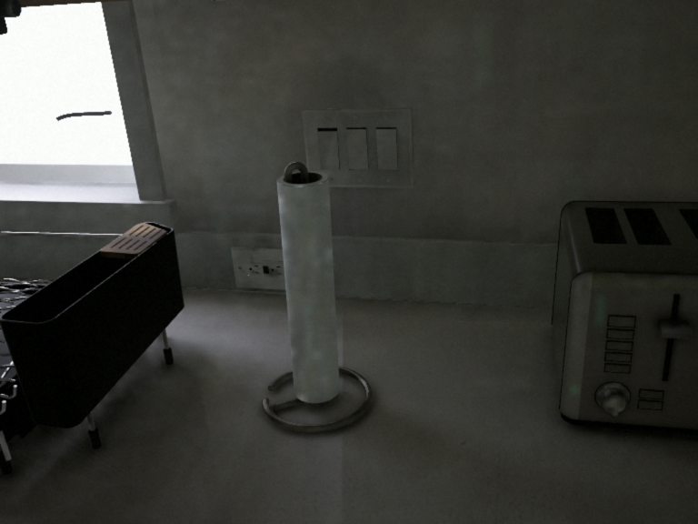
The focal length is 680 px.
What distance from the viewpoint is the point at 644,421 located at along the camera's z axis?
76.6 centimetres

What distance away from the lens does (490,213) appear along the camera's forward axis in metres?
1.033

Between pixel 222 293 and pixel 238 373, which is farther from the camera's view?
pixel 222 293

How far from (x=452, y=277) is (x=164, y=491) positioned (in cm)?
54.9

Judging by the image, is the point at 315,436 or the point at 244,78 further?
the point at 244,78

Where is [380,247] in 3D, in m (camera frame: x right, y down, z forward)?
(0.050, -0.023, 1.090)

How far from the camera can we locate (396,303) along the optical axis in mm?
1111

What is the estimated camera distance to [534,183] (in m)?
0.998

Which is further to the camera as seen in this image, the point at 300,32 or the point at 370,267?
the point at 370,267

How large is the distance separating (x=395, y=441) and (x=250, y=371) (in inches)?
10.06

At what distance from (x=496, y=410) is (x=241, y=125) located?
0.585 meters

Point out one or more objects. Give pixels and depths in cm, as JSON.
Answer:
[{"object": "paper towel roll", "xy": [312, 384], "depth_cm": 83.9}, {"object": "paper towel holder", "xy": [363, 409], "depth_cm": 83.6}, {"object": "black utensil holder", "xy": [73, 357], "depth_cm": 73.7}]

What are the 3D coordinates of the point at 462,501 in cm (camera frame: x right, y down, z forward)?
(11.6, 24.6, 69.6)

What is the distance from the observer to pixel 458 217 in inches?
41.29

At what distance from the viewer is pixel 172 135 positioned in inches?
43.79

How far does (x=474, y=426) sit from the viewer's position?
807 millimetres

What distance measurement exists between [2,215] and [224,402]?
25.35 inches

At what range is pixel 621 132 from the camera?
940 mm
